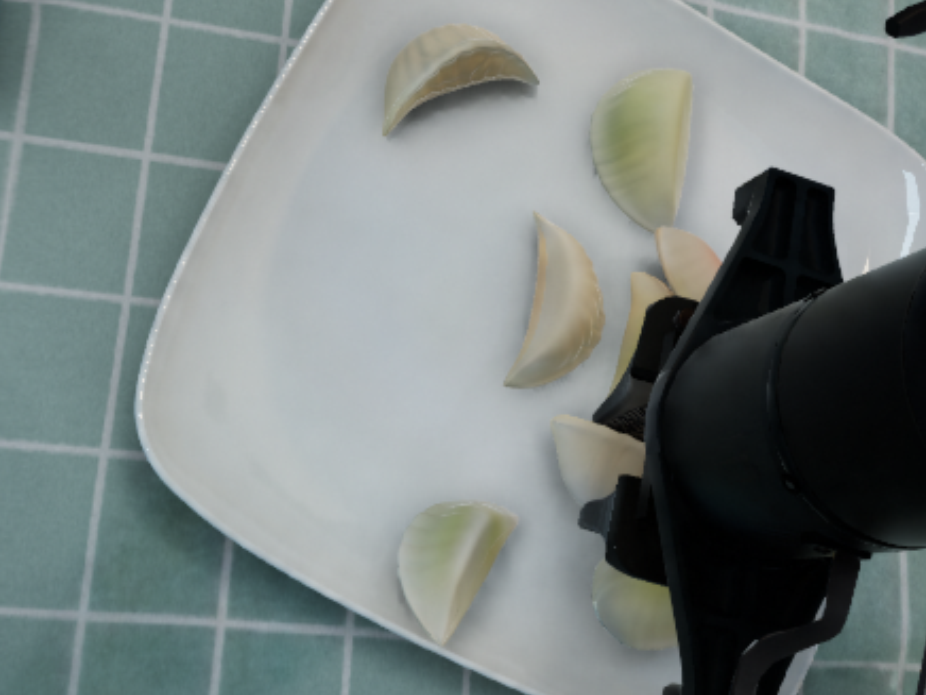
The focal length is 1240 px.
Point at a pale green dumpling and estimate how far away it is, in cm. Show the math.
Position in the image: (476, 536)
Endpoints: (401, 535), (482, 582)
Size in the image = √((482 - 401)² + (582 - 535)²) = 94 px
Physical size ≈ 2.8 cm
Distance from the camera = focal length × physical size / size in the image = 1240 × 2.8 / 94 = 36.9 cm
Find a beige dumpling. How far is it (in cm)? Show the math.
Position in the image: (566, 347)
Endpoints: (549, 382), (574, 238)
Size in the image = √((574 - 549)² + (382 - 238)²) = 146 px
Physical size ≈ 4.7 cm
Distance from the camera = focal length × physical size / size in the image = 1240 × 4.7 / 146 = 39.9 cm
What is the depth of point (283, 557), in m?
0.357
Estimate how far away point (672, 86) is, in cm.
40.7
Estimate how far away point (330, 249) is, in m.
0.394
